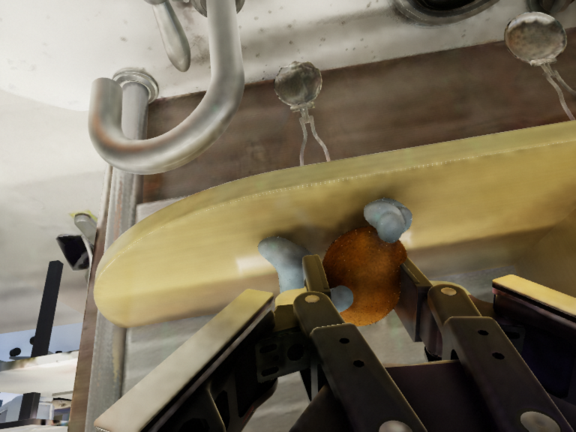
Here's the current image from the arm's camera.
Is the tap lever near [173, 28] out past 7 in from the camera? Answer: Yes
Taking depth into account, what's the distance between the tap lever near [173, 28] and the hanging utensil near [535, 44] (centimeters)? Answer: 28.7
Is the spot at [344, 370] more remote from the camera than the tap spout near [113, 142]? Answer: No
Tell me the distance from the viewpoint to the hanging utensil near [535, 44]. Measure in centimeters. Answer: 31.1
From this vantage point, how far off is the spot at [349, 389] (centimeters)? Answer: 7.6
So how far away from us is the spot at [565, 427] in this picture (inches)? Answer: 2.6
